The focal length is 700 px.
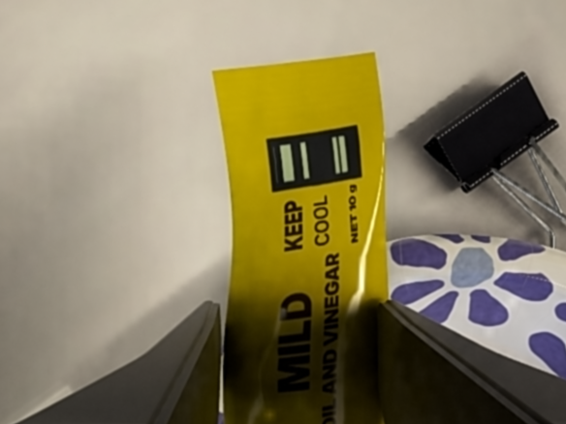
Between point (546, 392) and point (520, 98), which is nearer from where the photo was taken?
point (546, 392)

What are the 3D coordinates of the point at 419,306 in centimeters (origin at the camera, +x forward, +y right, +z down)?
(18.2, 3.5, 2.4)

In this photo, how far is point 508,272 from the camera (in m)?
0.171

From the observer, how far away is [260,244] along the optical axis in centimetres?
12.0

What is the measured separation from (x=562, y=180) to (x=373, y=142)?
0.094m

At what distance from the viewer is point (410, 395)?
9.8 cm

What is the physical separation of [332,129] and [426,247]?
5.8 cm

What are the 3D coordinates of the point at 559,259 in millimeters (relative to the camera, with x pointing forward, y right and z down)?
(172, 67, 12)

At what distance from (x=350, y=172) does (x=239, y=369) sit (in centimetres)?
3.9

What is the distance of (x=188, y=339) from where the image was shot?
8.8 centimetres

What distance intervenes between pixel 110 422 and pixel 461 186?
0.533 ft

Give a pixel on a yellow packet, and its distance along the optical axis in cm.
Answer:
[300, 143], 12.5 cm

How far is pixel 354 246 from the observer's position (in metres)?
0.120

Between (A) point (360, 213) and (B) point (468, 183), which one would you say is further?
(B) point (468, 183)

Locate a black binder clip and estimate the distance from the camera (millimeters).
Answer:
(482, 135), 201 millimeters

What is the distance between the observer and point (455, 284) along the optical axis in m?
0.174

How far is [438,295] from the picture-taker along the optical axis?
0.179m

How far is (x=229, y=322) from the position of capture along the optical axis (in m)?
0.121
